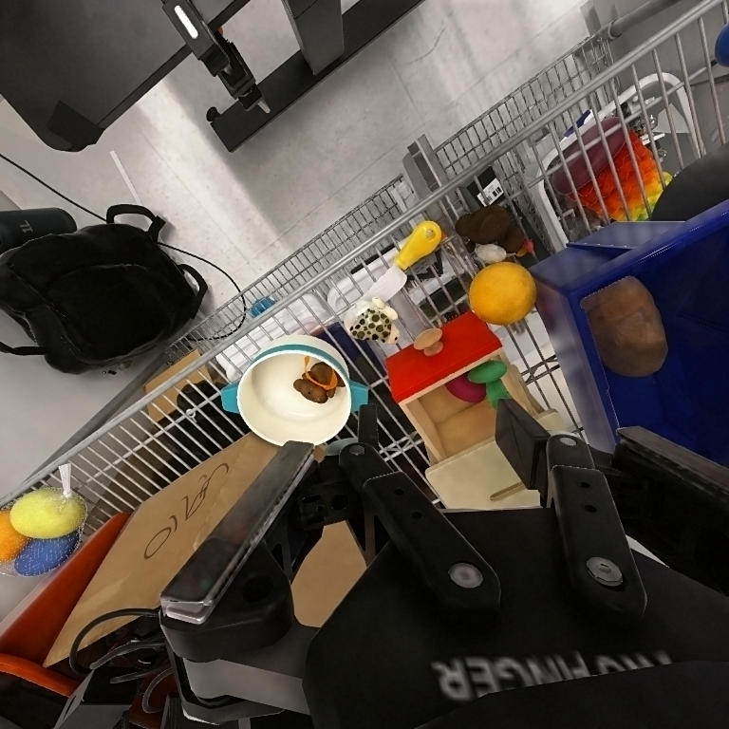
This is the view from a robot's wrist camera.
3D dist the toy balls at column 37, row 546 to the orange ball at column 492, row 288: 680 millimeters.
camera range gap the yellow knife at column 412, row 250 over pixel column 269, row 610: 314 millimeters.
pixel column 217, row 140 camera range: 969 millimeters.
